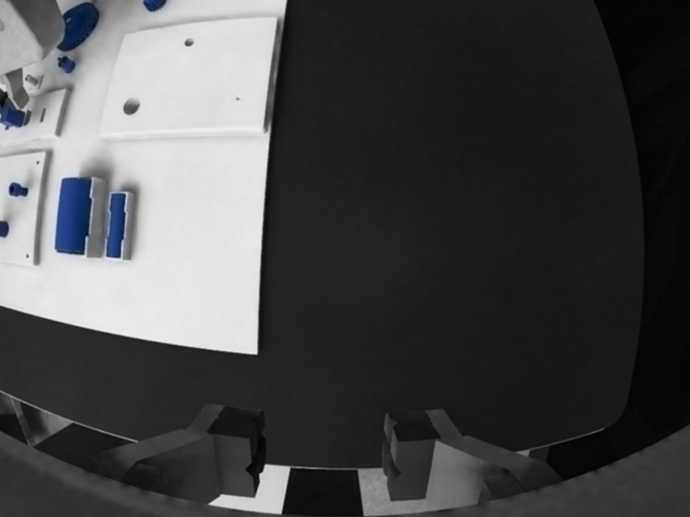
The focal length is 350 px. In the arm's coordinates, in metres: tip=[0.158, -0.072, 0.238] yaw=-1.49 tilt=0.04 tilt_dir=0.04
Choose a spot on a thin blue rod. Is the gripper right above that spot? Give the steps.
Thin blue rod: at (117, 229)
Going straight down, the gripper lands at: (328, 321)
Gap right in the image ≈ -0.166 m
Gap up in the image ≈ 0.063 m
Image right, in the arm's axes = (cos(yaw), sin(yaw)) = (cos(-1.49), sin(-1.49)) = (0.081, -0.997)
Image up, in the arm's axes = (-sin(yaw), cos(yaw)) = (0.997, 0.081)
Move = gap right × image right + gap up × image up = -0.166 × (0.081, -0.997) + 0.063 × (0.997, 0.081) = (0.049, 0.171) m
Target = tip + move = (0.158, -0.072) + (0.049, 0.171) = (0.207, 0.099) m
Length of the move = √(0.049² + 0.171²) = 0.178 m
Lined up (within 0.02 m)? 0.178 ≥ 0.02, so no
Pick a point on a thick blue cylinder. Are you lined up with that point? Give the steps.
Thick blue cylinder: at (71, 237)
Going straight down, the gripper lands at: (328, 321)
Gap right in the image ≈ -0.202 m
Gap up in the image ≈ 0.055 m
Image right, in the arm's axes = (cos(yaw), sin(yaw)) = (cos(-1.49), sin(-1.49)) = (0.081, -0.997)
Image up, in the arm's axes = (-sin(yaw), cos(yaw)) = (0.997, 0.081)
Move = gap right × image right + gap up × image up = -0.202 × (0.081, -0.997) + 0.055 × (0.997, 0.081) = (0.038, 0.206) m
Target = tip + move = (0.158, -0.072) + (0.038, 0.206) = (0.196, 0.134) m
Length of the move = √(0.038² + 0.206²) = 0.209 m
Lined up (within 0.02 m)? 0.209 ≥ 0.02, so no
